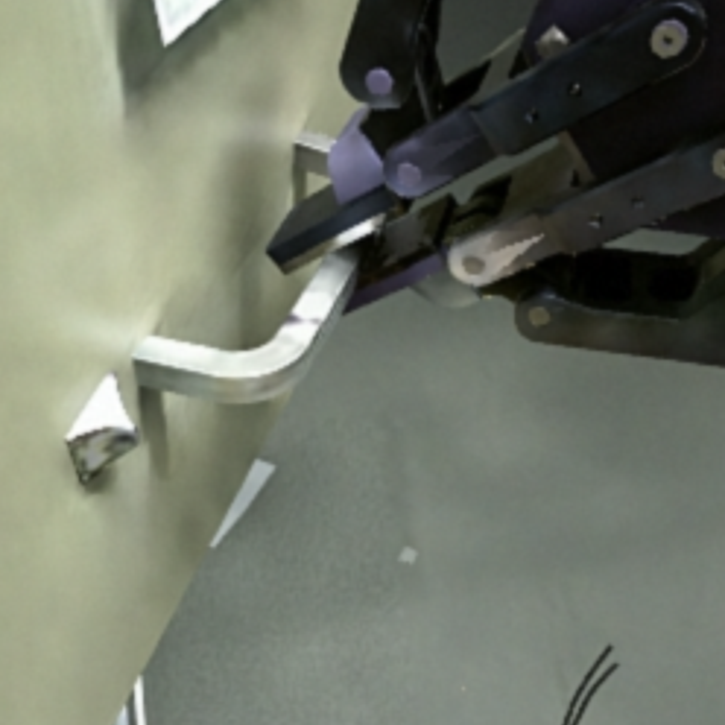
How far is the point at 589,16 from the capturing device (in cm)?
15.5

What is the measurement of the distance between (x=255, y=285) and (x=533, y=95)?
0.102 m

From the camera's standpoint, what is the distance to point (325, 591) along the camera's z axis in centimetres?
175.6

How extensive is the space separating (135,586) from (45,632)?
0.039 m

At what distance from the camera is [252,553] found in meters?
1.811

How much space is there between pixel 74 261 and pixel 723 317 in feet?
0.413

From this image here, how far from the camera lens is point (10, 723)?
0.552 feet

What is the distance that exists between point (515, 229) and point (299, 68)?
8.0cm

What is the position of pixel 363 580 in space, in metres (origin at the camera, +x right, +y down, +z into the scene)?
(0.007, 0.438, 1.779)

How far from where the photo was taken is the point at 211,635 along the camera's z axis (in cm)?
167.9

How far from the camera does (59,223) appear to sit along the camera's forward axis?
0.467ft

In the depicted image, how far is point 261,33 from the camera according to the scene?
200mm

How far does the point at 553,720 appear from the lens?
1.583 m

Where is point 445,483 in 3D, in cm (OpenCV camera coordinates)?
(19.0, 27.2, 196.7)

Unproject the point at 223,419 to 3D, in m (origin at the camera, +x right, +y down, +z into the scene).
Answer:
(-0.036, 0.016, 0.242)

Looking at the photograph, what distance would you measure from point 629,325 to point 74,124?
11.6cm

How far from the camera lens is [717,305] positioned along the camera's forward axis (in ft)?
0.591
